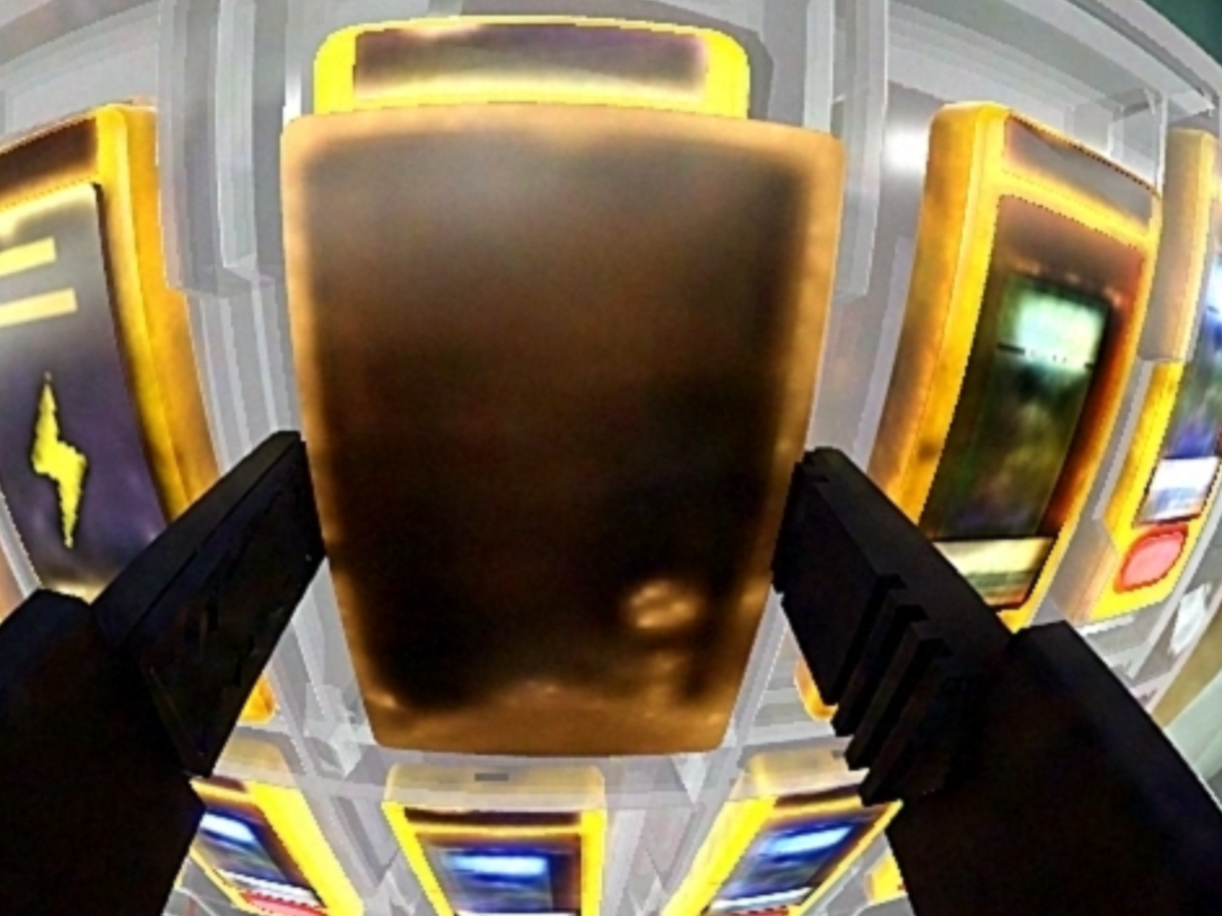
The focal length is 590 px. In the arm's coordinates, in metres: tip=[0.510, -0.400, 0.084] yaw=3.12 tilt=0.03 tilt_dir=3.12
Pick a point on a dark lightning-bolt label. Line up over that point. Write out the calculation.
Dark lightning-bolt label: at (53, 247)
Going straight down, the gripper lands at: (553, 435)
Offset right in the picture ~ -0.082 m
Offset up in the picture ~ 0.033 m
Picture right, in the arm's axes = (cos(yaw), sin(yaw)) = (cos(3.12), sin(3.12)) = (-1.000, 0.022)
Picture up, in the arm's axes = (-sin(yaw), cos(yaw)) = (-0.022, -1.000)
Move = offset right * picture right + offset up * picture up = -0.082 * (-1.000, 0.022) + 0.033 * (-0.022, -1.000) = (0.081, -0.035) m
New position = tip + move = (0.510, -0.400) + (0.081, -0.035) = (0.591, -0.435) m
Length of the move = sqrt(0.081**2 + (-0.035)**2) = 0.088 m
Lined up to begin with (within 0.02 m)? 0.088 >= 0.02, so no
